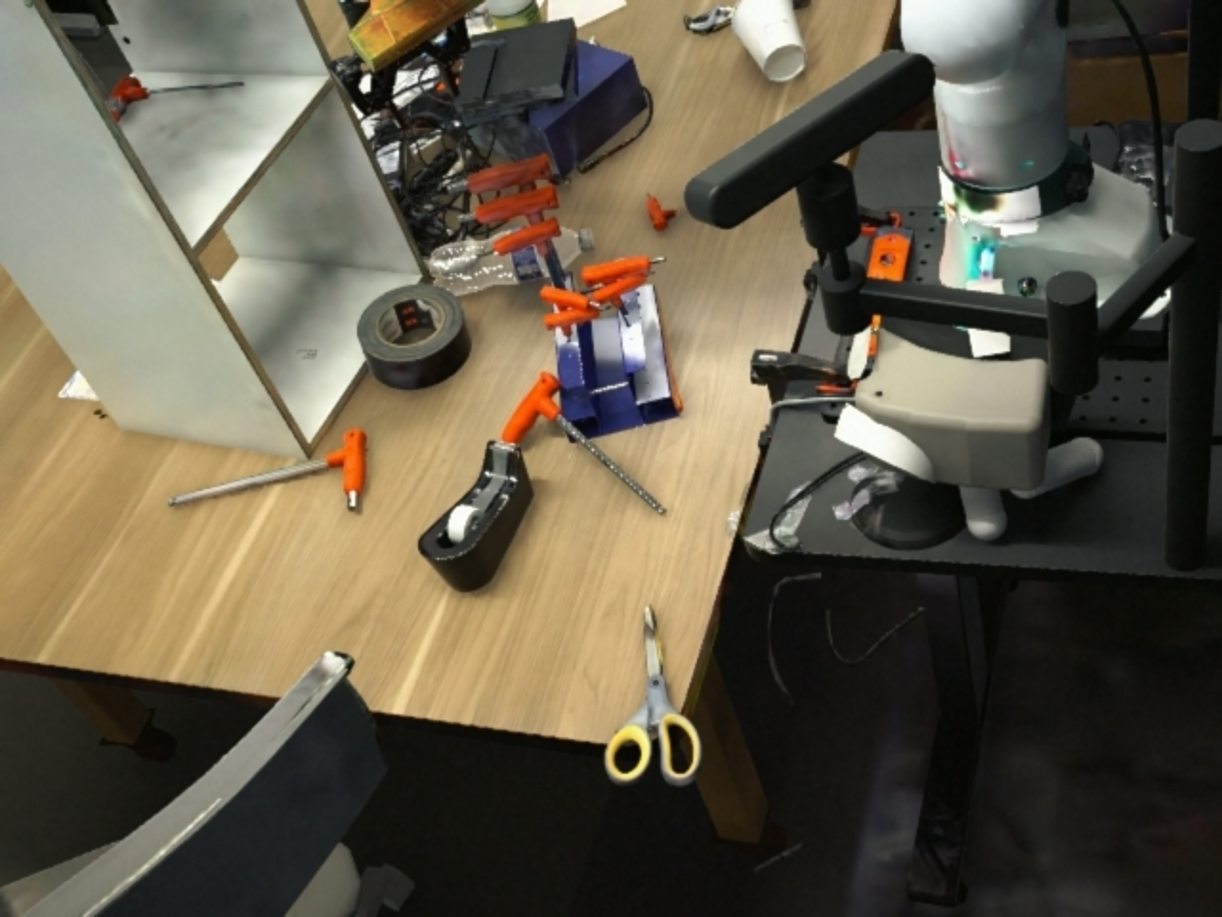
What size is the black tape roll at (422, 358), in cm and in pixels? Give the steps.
True span ~ 12.3 cm
Opposite edges: (364, 353), (465, 320)
Span in the image = sqrt((465 - 364)**2 + (353 - 320)**2) = 106 px
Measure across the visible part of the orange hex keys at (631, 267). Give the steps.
True span ~ 9.1 cm
Opposite edges: (582, 279), (665, 260)
Span in the image = sqrt((665 - 582)**2 + (279 - 260)**2) = 85 px
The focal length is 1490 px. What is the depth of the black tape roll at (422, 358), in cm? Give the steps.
Distance = focal length * true span / span in the image = 1490 * 12.3 / 106 = 172.9 cm
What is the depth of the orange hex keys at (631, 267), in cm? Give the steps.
Distance = focal length * true span / span in the image = 1490 * 9.1 / 85 = 159.5 cm
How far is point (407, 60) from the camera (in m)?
1.447
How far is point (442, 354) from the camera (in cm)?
172.2
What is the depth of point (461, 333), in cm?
173.8
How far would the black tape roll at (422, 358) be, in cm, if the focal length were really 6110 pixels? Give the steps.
Distance = focal length * true span / span in the image = 6110 * 12.3 / 106 = 709.0 cm
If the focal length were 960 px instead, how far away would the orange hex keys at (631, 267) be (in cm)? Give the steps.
Distance = focal length * true span / span in the image = 960 * 9.1 / 85 = 102.8 cm
